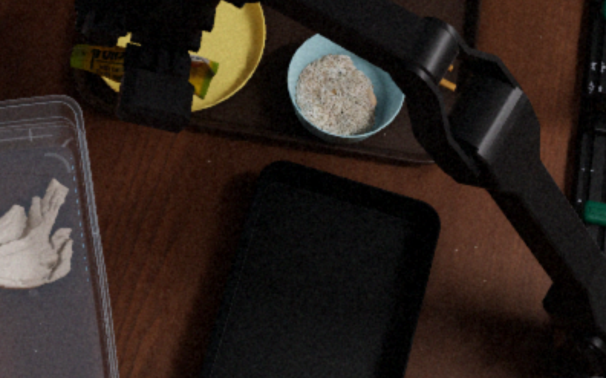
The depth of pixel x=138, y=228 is one hundred thirty-nine centimetres.
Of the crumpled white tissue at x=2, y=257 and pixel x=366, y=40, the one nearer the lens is pixel x=366, y=40.
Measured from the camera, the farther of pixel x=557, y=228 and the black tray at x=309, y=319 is the black tray at x=309, y=319.
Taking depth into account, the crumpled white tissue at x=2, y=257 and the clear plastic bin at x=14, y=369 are eleven centimetres apart.
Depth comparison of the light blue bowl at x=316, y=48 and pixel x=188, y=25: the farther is the light blue bowl at x=316, y=48.
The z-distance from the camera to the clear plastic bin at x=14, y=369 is one hundred thirty-two centimetres.
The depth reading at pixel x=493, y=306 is one hundred forty-one centimetres.
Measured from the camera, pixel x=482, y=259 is one hundred forty-two centimetres away.
